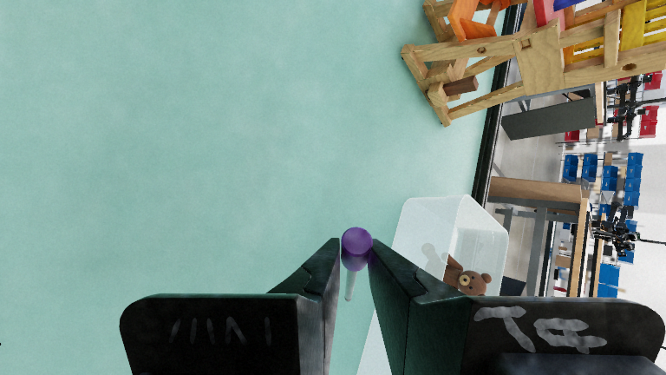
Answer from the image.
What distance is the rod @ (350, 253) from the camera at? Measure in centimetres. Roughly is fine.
9 centimetres.
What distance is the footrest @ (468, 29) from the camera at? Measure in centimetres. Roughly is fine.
22 centimetres.
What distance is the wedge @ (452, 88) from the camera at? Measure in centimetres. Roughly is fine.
26 centimetres.
